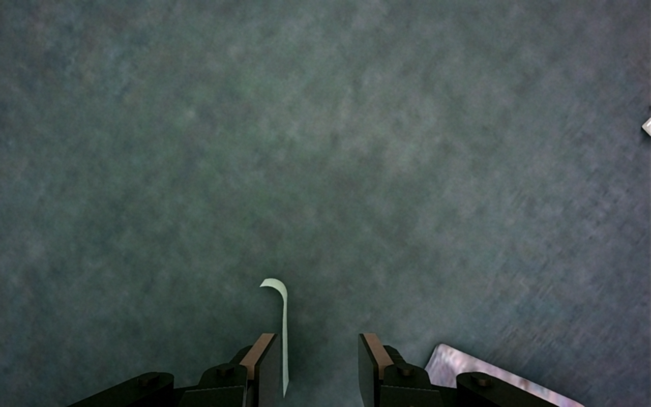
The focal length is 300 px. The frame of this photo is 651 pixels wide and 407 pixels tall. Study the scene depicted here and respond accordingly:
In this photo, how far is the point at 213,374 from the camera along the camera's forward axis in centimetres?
8.3

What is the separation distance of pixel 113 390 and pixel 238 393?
1.44 inches

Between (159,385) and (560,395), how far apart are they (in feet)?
0.749

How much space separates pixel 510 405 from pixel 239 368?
6.9 cm

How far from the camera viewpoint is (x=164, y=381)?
0.079 metres

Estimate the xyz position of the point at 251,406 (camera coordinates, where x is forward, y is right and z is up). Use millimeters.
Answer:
(88, -22, -59)

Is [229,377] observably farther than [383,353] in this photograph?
No

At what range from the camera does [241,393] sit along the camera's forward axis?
0.205 ft

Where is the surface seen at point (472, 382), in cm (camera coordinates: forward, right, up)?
(7.8, 3.8, -4.6)

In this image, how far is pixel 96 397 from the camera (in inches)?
2.79

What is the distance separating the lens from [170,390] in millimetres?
78

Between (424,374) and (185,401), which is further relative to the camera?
(424,374)

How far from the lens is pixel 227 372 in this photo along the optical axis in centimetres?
8.3

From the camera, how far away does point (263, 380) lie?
0.319ft

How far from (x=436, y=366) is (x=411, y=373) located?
0.118 meters

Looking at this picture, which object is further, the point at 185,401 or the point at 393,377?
the point at 393,377

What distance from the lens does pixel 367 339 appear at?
0.385 feet
